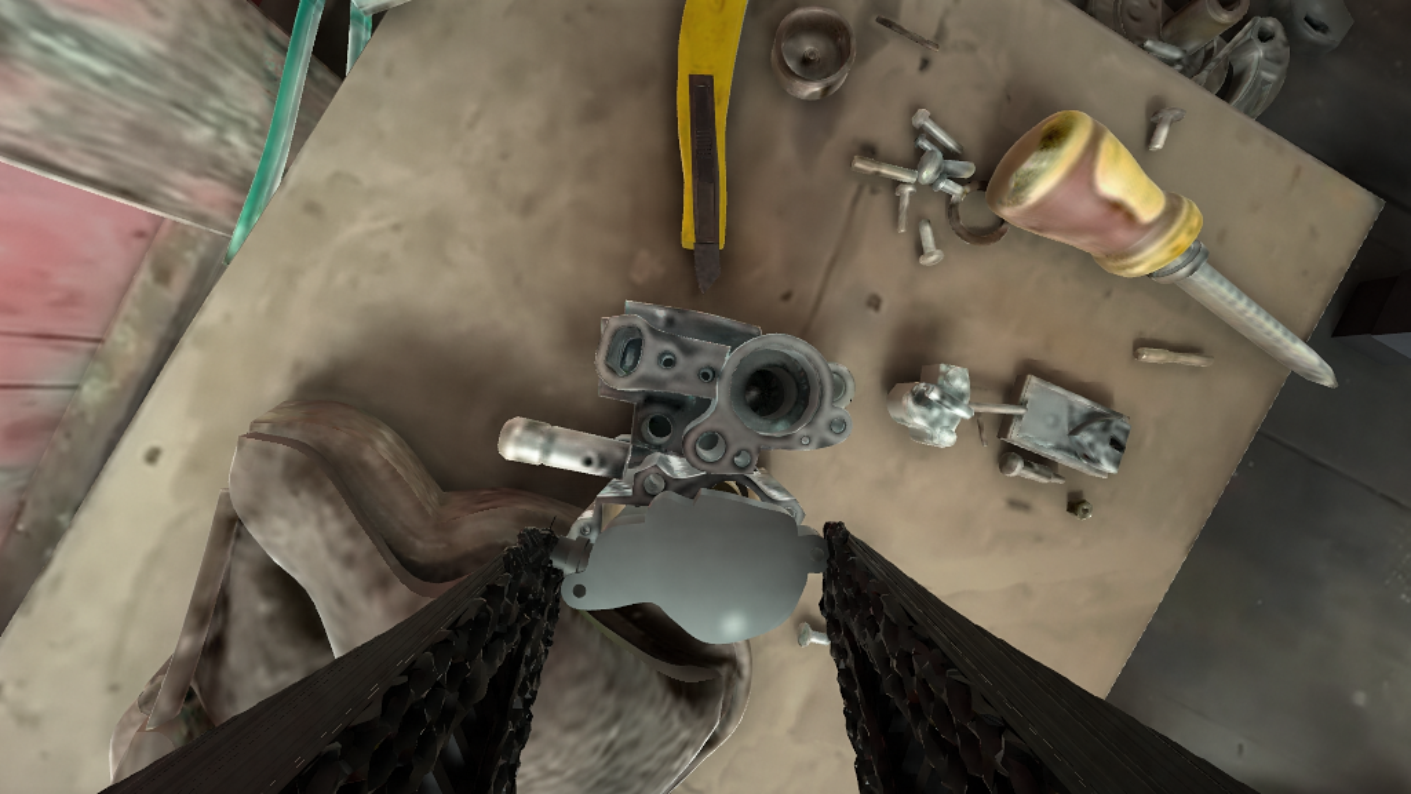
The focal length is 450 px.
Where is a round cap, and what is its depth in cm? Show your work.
Position in the image: (805, 57)
Opposite edges: (775, 33), (848, 70)
Apparent span = sqrt((848 - 775)**2 + (70 - 33)**2) = 82 px
Real span ~ 2.7 cm
Depth = focal length * real span / apparent span = 450 * 2.7 / 82 = 14.8 cm
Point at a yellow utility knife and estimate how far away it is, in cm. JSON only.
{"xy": [699, 44], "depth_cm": 14.6}
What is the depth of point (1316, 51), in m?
0.268
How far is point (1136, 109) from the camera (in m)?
0.163
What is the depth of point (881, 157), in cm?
15.9
